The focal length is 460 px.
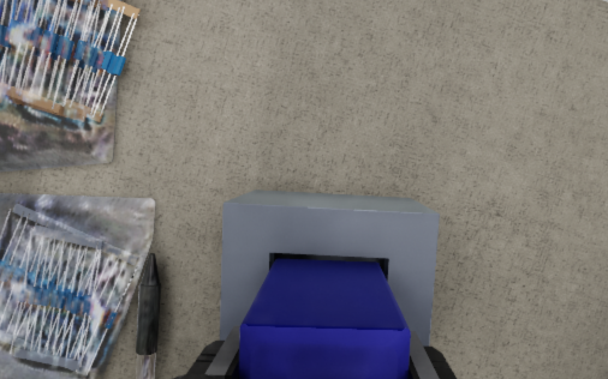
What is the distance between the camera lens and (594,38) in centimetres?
24.8

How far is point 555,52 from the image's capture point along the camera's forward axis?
0.249 m

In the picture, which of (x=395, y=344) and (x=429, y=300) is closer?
(x=395, y=344)

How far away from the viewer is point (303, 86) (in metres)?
0.260

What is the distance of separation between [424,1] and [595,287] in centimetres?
19.2

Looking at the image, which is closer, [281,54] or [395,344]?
[395,344]

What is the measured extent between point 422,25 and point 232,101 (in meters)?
0.113

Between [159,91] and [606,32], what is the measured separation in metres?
0.250

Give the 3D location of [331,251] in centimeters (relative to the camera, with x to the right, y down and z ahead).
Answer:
(1.1, 2.6, 18.9)

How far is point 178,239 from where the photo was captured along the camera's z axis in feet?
0.889

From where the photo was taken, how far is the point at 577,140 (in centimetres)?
25.2

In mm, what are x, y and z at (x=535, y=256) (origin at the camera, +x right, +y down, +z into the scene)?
(135, 39, 258)

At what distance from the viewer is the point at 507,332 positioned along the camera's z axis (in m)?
0.262

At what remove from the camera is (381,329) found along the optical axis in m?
0.116

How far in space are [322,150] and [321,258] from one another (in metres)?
0.078

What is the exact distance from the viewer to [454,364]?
26.5cm

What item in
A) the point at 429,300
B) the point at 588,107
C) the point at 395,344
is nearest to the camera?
the point at 395,344
